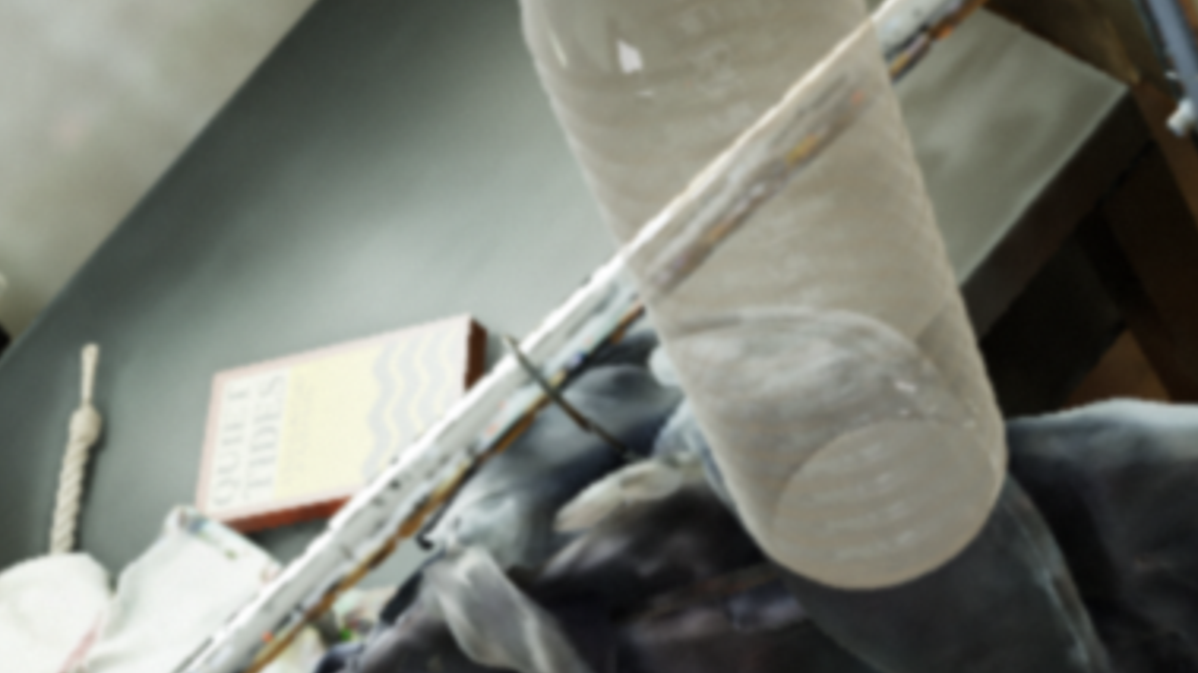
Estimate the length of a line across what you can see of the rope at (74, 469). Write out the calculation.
Physical span ≈ 10.0 cm
Edge pixels: (54, 555), (90, 405)
Span in pixels = √((90 − 54)² + (555 − 405)²) = 154 px
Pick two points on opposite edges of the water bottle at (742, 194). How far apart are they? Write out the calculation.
Physical span ≈ 6.1 cm
Edge pixels: (616, 249), (903, 126)
Span in pixels = √((903 − 616)² + (249 − 126)²) = 312 px
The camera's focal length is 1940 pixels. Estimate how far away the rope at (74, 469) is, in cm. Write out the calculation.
Depth = focal length × physical span ÷ span in pixels = 1940 × 10.0 ÷ 154 = 126.0 cm
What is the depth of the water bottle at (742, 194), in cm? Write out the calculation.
Depth = focal length × physical span ÷ span in pixels = 1940 × 6.1 ÷ 312 = 37.9 cm
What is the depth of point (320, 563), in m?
0.57
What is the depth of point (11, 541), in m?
1.24
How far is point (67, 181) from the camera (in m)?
1.56
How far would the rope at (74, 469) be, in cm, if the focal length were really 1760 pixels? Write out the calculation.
Depth = focal length × physical span ÷ span in pixels = 1760 × 10.0 ÷ 154 = 114.3 cm
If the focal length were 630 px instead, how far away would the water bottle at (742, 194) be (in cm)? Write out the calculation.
Depth = focal length × physical span ÷ span in pixels = 630 × 6.1 ÷ 312 = 12.3 cm
